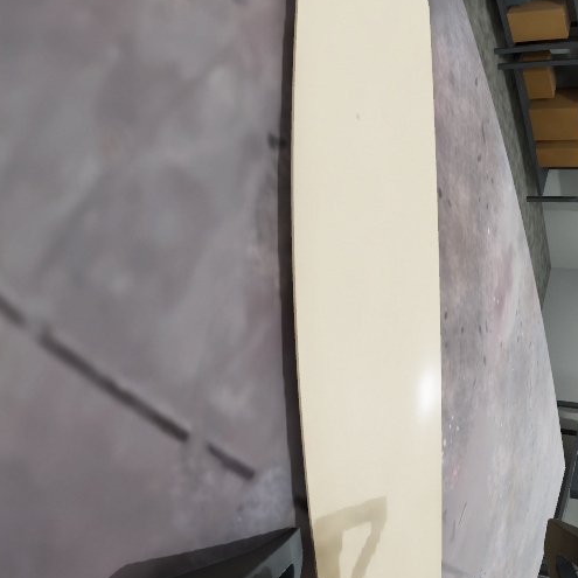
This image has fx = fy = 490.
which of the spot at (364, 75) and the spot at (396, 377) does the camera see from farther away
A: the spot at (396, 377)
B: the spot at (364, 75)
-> A
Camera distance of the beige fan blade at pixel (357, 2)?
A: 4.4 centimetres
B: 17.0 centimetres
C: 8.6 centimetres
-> B
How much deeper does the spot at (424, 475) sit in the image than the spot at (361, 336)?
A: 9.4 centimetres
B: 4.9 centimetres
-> B
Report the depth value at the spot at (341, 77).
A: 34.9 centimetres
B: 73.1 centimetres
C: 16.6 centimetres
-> C
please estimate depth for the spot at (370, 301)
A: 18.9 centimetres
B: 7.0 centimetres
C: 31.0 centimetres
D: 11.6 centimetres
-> A
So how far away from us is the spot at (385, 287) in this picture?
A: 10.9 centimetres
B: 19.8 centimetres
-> B
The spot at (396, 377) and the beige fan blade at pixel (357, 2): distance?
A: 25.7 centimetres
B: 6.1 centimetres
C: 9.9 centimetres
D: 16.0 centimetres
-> D
